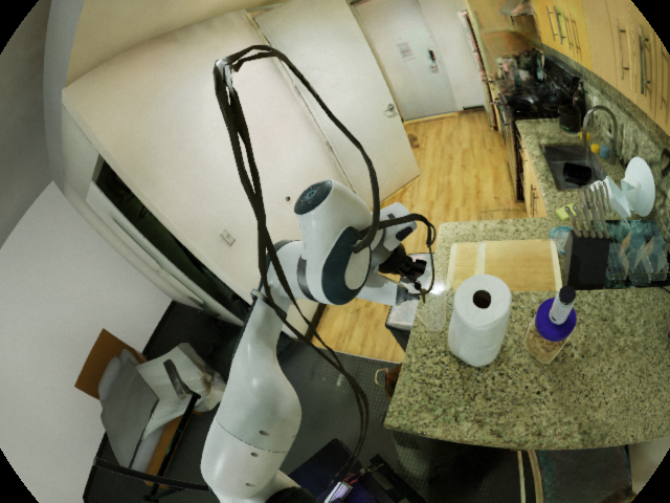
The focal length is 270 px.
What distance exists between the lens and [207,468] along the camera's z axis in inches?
9.11

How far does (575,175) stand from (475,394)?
4.934 ft

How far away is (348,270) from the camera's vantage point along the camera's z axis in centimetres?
35.3

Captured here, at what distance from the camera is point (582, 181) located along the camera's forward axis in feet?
3.436

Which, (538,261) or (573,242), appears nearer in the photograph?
(573,242)

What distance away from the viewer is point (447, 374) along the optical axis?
0.692m

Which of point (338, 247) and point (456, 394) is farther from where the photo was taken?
point (456, 394)

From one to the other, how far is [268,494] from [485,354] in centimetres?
58.4

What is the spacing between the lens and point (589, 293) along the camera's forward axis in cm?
58.1

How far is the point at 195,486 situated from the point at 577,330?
126.4 centimetres

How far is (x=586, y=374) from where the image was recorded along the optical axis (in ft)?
1.490

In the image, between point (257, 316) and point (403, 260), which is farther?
point (403, 260)

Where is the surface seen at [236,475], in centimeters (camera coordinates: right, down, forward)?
(-11.9, 26.8, 22.6)

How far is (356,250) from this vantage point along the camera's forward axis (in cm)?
34.4

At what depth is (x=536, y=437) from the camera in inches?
17.16

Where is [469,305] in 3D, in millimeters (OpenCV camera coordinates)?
(295, 118, 529)

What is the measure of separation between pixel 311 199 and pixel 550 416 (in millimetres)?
797
